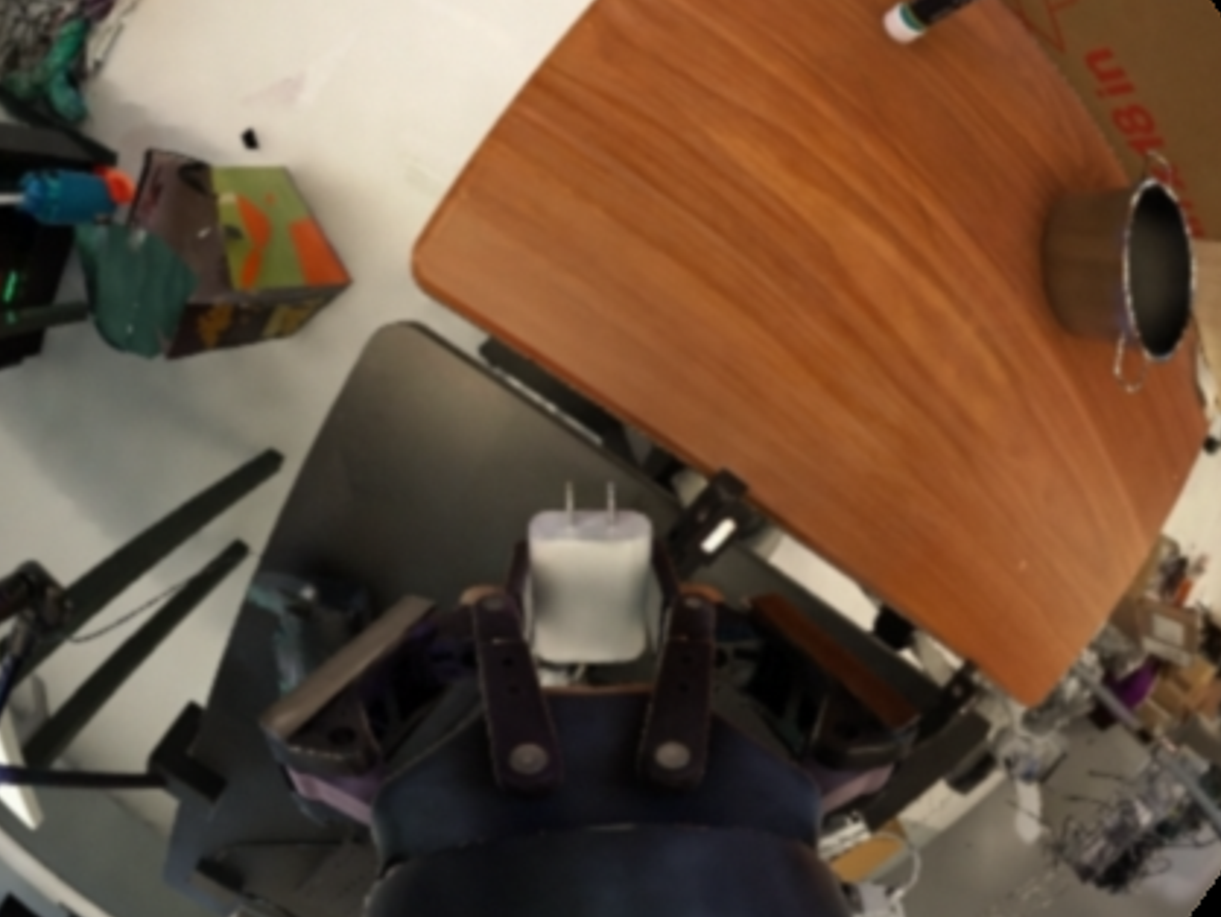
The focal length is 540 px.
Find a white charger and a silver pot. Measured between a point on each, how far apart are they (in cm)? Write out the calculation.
White charger: pixel (582, 547), depth ≈ 15.9 cm
Silver pot: pixel (1091, 278), depth ≈ 17.3 cm
Offset in the image plane ≈ 28.6 cm
Depth offset = 17.3 - 15.9 = 1.4 cm
Distance = √(offset in the image plane² + depth offset²) = √(28.6² + 1.4²) = 28.6 cm
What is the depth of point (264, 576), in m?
0.251
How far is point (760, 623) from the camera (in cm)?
12.7
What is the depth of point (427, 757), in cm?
8.8
